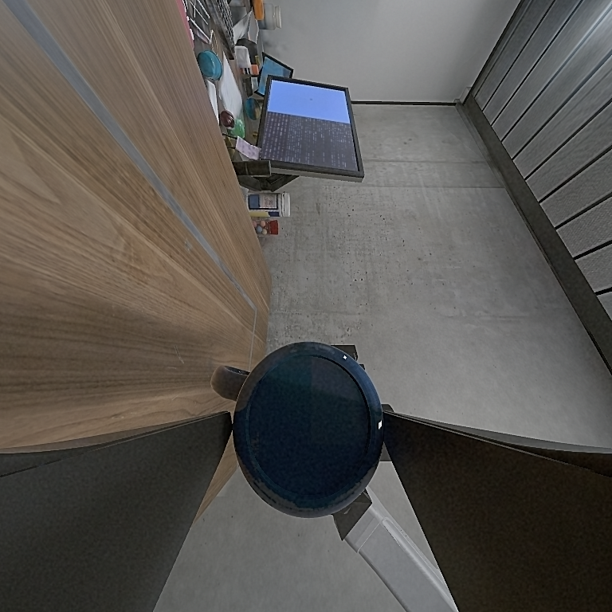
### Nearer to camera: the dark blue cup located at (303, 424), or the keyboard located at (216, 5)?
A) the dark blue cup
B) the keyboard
A

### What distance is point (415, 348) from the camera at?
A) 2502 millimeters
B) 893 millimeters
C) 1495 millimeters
B

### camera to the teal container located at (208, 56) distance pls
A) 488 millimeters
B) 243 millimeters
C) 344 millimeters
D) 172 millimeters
A

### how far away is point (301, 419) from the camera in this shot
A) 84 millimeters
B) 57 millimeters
A

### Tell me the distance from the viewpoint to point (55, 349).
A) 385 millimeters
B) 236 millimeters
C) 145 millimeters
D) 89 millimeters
C

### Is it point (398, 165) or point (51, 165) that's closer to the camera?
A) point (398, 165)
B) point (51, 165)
B

